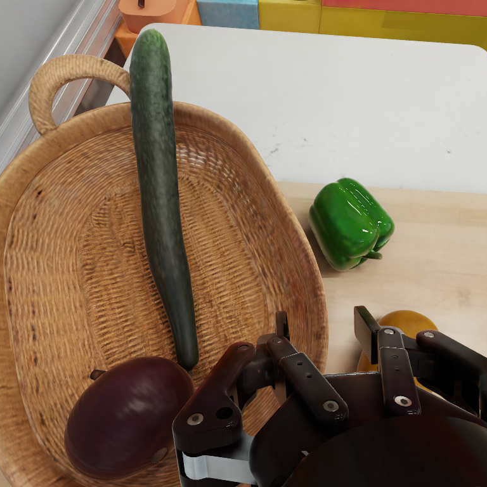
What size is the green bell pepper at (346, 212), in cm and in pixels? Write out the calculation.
Real size ≈ 8.6 cm
Edge pixels: (331, 182), (369, 258)
Apparent size = √((369 − 331)² + (258 − 182)²) = 85 px
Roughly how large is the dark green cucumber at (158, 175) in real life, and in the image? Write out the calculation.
Real size ≈ 31.8 cm
Edge pixels: (144, 30), (177, 362)
Apparent size = √((177 − 144)² + (362 − 30)²) = 334 px
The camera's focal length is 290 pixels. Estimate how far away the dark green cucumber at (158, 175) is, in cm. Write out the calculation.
Depth = focal length × real size / apparent size = 290 × 31.8 / 334 = 27.6 cm
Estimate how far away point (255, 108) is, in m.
0.440
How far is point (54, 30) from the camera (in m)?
0.565
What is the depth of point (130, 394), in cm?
19.3
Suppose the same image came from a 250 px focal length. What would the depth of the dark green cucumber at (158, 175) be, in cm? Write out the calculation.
Depth = focal length × real size / apparent size = 250 × 31.8 / 334 = 23.8 cm
